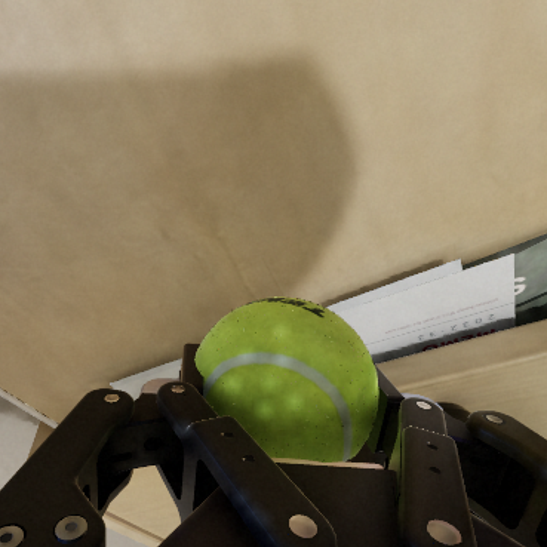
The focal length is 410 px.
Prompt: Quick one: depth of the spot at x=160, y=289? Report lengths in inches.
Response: 7.7

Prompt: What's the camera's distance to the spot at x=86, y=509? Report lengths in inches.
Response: 2.5

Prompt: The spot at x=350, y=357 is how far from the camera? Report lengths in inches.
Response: 5.0

